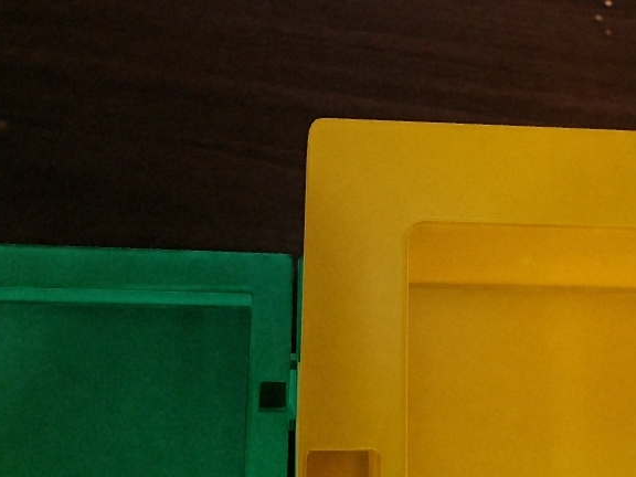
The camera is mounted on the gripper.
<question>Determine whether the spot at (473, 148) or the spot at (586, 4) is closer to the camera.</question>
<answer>the spot at (473, 148)</answer>
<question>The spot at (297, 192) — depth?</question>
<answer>23.8 centimetres</answer>
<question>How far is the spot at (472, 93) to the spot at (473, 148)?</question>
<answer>20.2 centimetres</answer>
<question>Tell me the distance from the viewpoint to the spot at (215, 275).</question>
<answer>15.2 centimetres</answer>
